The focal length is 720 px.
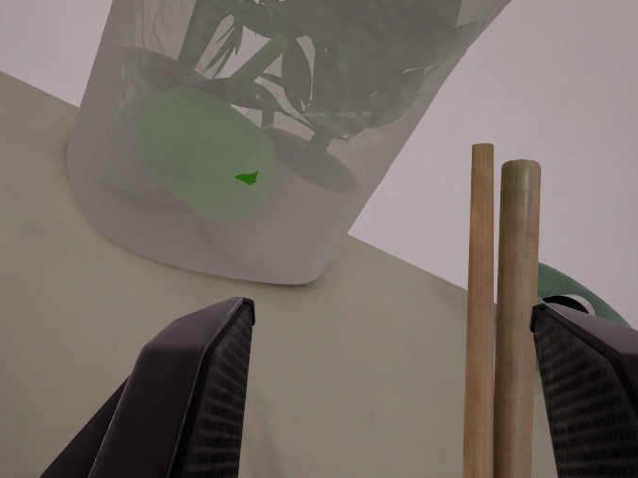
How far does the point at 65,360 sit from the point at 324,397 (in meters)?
0.16

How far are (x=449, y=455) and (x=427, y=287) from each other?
23.6cm

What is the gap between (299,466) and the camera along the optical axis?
0.38 metres

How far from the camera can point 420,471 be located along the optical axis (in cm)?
42.6

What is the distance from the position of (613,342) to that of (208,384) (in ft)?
0.14

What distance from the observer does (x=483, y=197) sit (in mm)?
159

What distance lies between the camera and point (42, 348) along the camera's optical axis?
0.35 meters

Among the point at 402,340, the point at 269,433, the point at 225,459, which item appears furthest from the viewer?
the point at 402,340

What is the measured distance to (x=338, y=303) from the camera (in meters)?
0.55

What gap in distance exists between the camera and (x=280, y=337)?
0.47 metres

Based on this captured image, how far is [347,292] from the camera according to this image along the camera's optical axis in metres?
0.58

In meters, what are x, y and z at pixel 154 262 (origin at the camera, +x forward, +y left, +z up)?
(0.469, 0.108, -0.015)

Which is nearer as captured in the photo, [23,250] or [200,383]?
[200,383]

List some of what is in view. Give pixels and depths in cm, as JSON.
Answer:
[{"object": "wooden chopstick", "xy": [479, 468], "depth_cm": 15.9}]

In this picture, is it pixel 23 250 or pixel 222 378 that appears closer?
pixel 222 378

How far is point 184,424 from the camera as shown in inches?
2.60

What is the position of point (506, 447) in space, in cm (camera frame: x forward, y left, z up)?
(16.2, -4.2, -4.7)

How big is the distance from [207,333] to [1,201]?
40.2cm
